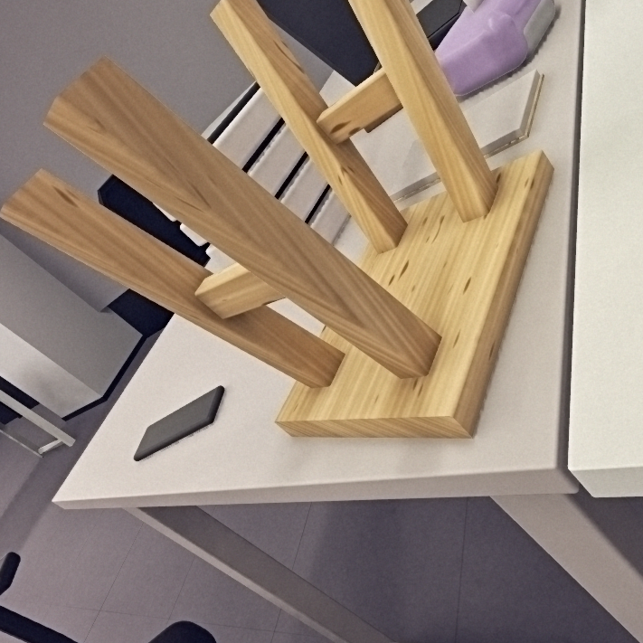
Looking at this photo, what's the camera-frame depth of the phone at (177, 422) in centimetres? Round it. about 56 centimetres
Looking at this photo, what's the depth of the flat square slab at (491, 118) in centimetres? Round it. about 52 centimetres
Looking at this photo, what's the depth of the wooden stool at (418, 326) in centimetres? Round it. about 31 centimetres
